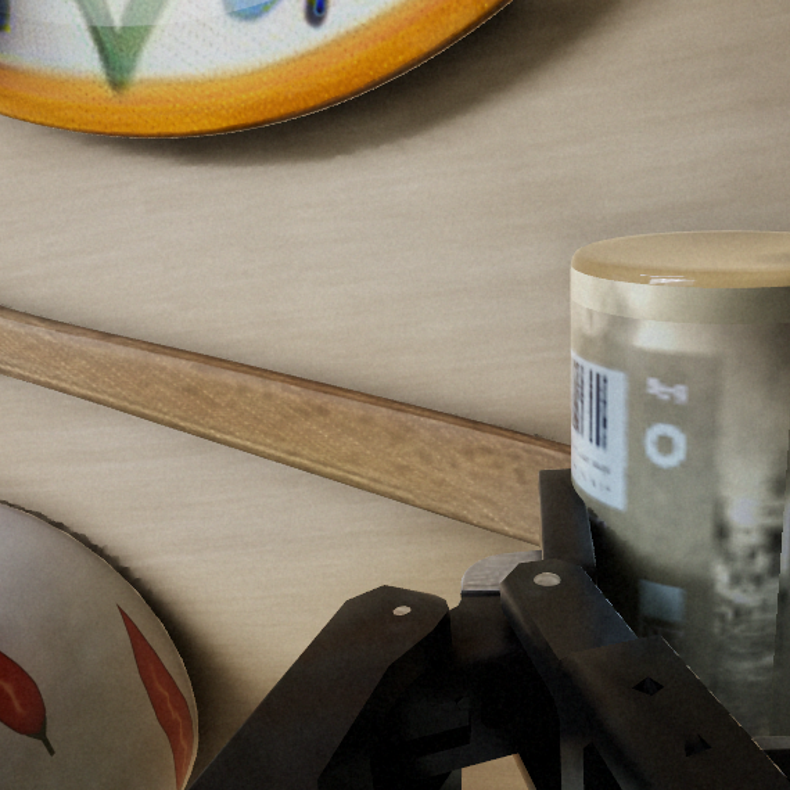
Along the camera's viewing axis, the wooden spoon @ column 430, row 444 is 0.22 m out.
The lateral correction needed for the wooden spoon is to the left.
